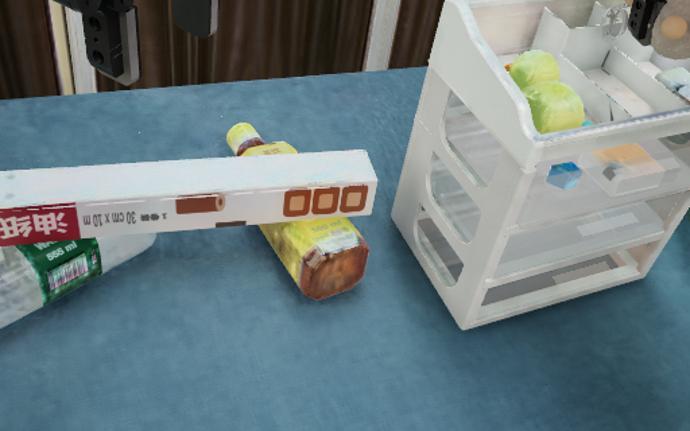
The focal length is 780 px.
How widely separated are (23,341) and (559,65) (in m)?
0.491

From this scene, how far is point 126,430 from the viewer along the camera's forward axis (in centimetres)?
57.6

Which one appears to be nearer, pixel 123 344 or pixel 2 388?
pixel 2 388

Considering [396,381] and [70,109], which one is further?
[70,109]

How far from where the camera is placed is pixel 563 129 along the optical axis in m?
0.555

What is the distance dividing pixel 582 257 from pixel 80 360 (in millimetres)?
431

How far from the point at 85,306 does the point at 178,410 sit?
13.0cm

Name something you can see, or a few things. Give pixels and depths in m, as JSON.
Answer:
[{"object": "long white box", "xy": [96, 214], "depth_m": 0.614}]

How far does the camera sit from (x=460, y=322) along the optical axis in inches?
26.98

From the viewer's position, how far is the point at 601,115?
0.611 metres

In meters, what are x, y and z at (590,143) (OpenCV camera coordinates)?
(0.183, -0.054, 0.577)

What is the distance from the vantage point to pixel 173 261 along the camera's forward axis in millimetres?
702

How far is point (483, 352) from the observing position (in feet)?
2.211

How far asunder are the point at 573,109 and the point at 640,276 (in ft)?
0.912

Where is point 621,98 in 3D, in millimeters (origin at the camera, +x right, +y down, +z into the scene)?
(230, -97, 644)

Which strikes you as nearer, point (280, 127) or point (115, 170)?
point (115, 170)

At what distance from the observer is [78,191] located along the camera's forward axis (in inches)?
23.95

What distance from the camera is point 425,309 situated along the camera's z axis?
70.1cm
